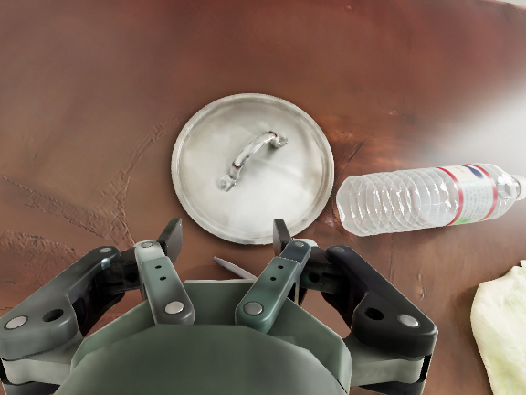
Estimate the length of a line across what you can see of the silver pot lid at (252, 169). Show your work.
Actual size ≈ 19.1 cm
Opposite edges: (171, 169), (334, 169)
Size in pixels = 334 - 171 = 163 px
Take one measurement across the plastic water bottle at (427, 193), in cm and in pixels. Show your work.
Actual size ≈ 6.0 cm
Opposite edges: (425, 168), (431, 227)
Size in pixels = sqrt((431 - 425)^2 + (227 - 168)^2) = 59 px
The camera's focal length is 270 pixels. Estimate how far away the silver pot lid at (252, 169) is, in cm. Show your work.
Depth = focal length * actual size / size in pixels = 270 * 19.1 / 163 = 31.6 cm
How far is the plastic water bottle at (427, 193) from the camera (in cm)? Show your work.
Depth = focal length * actual size / size in pixels = 270 * 6.0 / 59 = 27.5 cm
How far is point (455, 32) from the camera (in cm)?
40.6
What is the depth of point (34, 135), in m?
0.334
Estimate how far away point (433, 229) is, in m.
0.318
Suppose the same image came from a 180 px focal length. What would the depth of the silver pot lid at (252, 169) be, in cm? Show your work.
Depth = focal length * actual size / size in pixels = 180 * 19.1 / 163 = 21.1 cm
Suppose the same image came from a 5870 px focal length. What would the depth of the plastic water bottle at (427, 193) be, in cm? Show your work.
Depth = focal length * actual size / size in pixels = 5870 * 6.0 / 59 = 596.9 cm
